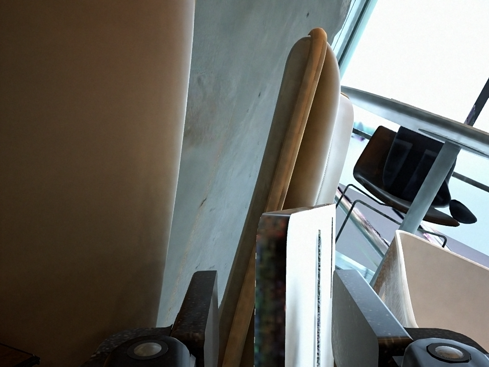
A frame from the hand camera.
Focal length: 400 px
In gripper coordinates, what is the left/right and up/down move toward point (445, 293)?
The in-plane displacement from the gripper axis to point (445, 293) amounts to 222 millimetres to the right and 128 millimetres down.
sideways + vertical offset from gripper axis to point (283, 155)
Aligning the claw with point (283, 155) in gripper coordinates takes 9 millimetres to the right and 37 millimetres up.
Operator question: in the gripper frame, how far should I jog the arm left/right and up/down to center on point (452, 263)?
It's 229 millimetres to the right and 94 millimetres down.
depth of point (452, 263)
Somewhere near 450 millimetres.
